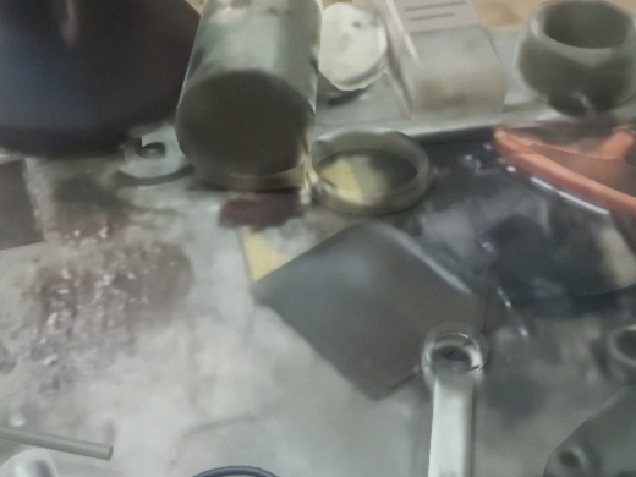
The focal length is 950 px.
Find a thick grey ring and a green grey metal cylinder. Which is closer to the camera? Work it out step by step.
Thick grey ring: pixel (575, 65), depth ≈ 54.3 cm
Green grey metal cylinder: pixel (230, 120), depth ≈ 48.5 cm
Depths: 48.5 < 54.3
Closer to the camera: green grey metal cylinder
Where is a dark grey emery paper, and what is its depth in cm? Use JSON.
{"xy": [363, 314], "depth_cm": 43.0}
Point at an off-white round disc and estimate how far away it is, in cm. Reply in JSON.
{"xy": [351, 40], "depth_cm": 59.0}
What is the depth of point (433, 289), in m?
0.441
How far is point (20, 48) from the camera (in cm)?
53.5
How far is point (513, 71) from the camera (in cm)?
58.6
